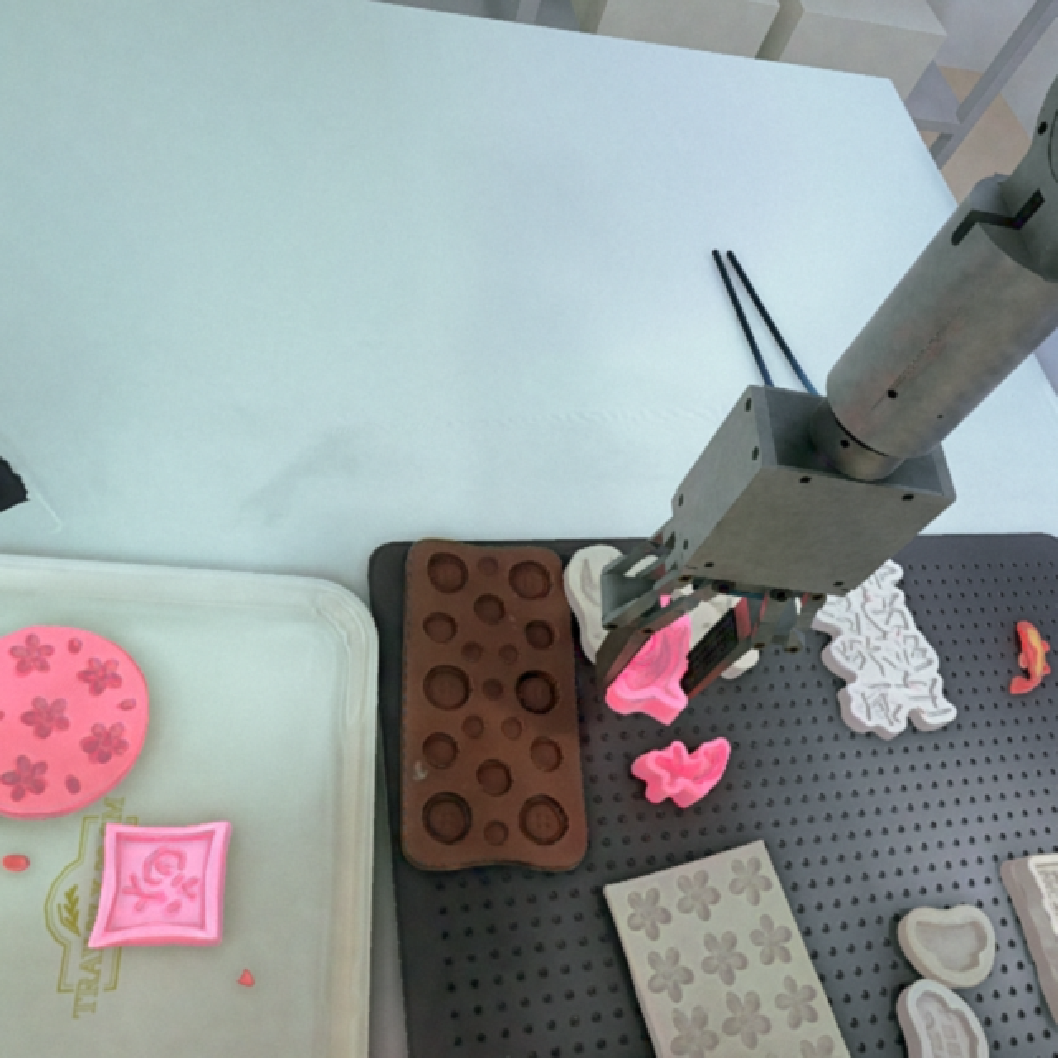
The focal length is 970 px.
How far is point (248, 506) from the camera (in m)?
0.637
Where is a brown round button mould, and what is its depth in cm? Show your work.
Location: (518, 676)
Endpoints: (493, 547), (493, 864)
Apparent span = 864 - 547 = 317 px
Physical span ≈ 20.7 cm
Depth = focal length × physical span / apparent span = 970 × 20.7 / 317 = 63.3 cm
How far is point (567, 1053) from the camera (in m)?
0.515
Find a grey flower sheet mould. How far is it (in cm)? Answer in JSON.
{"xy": [695, 957], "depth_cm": 54.8}
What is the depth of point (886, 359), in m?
0.316
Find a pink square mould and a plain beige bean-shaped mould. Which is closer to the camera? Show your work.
Pink square mould: at (152, 898), depth ≈ 49.2 cm
Plain beige bean-shaped mould: at (959, 953), depth ≈ 59.6 cm
Comparison: 49.2 < 59.6
Answer: pink square mould
